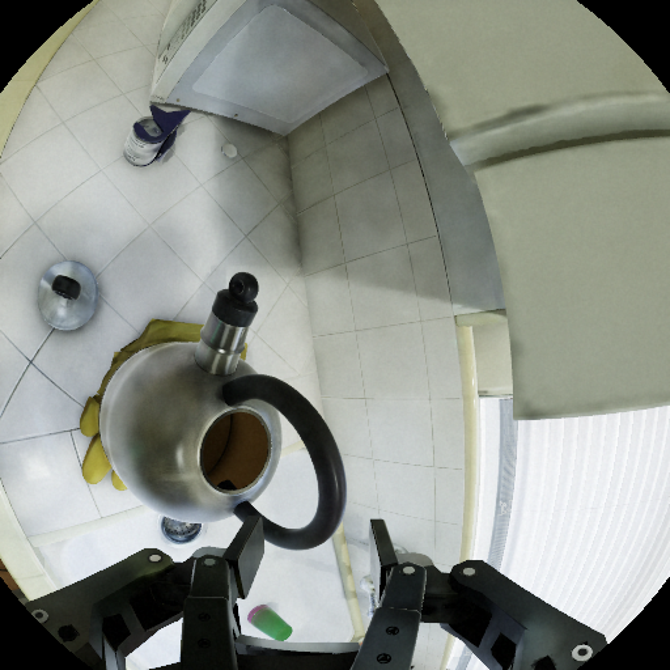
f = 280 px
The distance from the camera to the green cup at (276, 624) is 0.415m.
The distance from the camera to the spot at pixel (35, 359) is 0.174m.
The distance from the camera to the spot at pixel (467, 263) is 0.327m.
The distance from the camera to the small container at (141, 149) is 0.240m.
